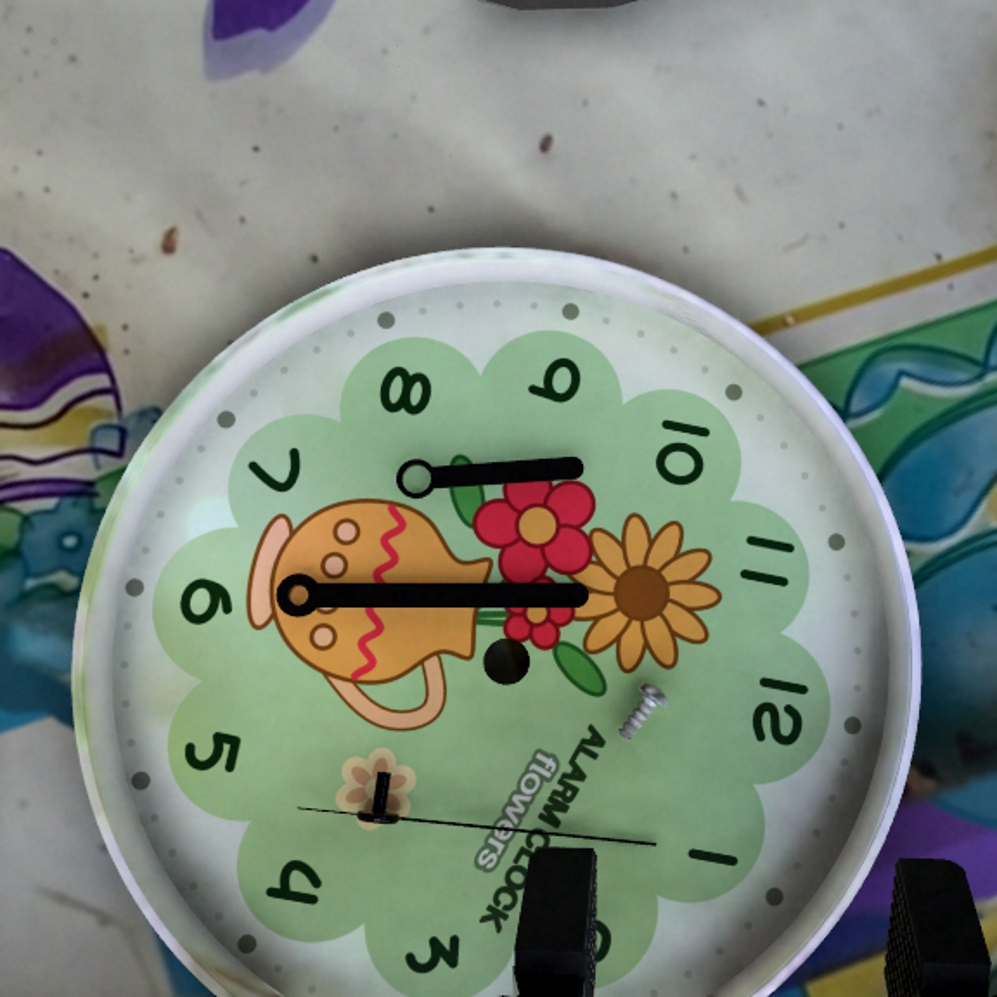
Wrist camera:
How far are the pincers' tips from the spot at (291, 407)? 103 mm.
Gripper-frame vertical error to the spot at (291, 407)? 43 mm up.
